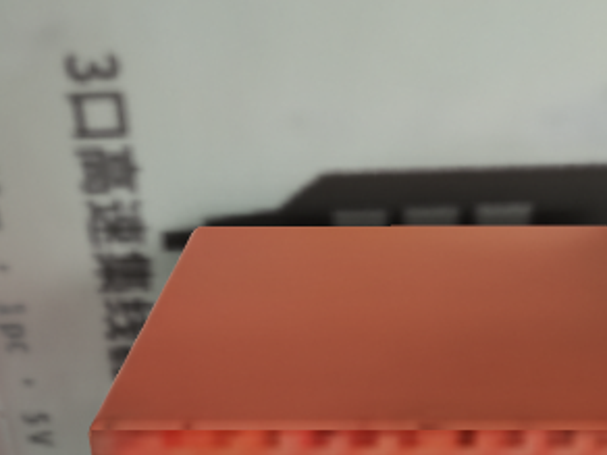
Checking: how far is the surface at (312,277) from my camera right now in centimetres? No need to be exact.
14 centimetres

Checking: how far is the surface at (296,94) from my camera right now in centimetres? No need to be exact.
17 centimetres

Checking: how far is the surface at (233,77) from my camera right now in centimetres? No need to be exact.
17 centimetres

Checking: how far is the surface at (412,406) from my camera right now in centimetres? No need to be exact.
11 centimetres

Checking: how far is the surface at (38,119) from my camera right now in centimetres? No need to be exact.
18 centimetres

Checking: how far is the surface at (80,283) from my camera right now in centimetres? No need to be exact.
19 centimetres

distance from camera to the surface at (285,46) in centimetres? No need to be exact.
17 centimetres

